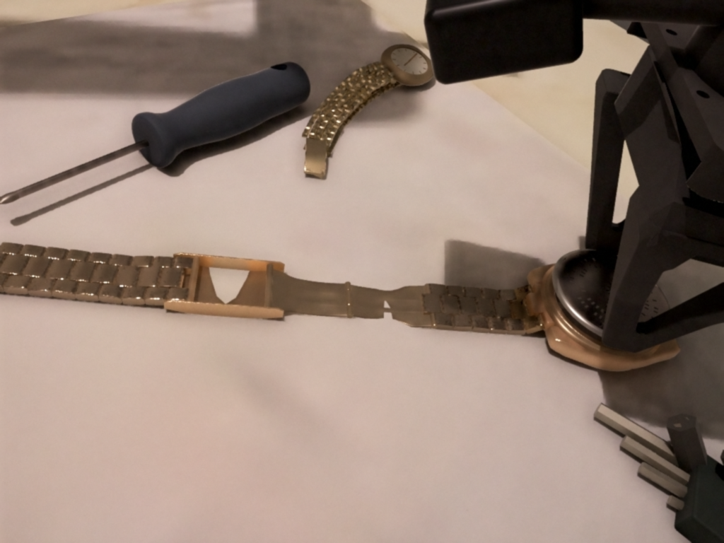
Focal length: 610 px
What's the camera's distance to the large gold watch at x=57, y=275? A rough figure will do. Don't use digits. Twenty-two centimetres.
Checking: how far is the large gold watch at x=57, y=275 from the blue handled screwdriver at x=201, y=120? A rough figure will do. Don't use digits. Ten centimetres.
Could you figure out which of the spot at x=493, y=59 and the small gold watch at x=322, y=138 is farther away? The small gold watch at x=322, y=138.
How far off is the spot at x=439, y=455 from whoever took this picture? A rough figure will do. Don't use digits. Twenty-one centimetres.
What's the distance to the spot at x=225, y=13 from the camera position? A rough figure will do. Don't use digits. Thirty-nine centimetres.
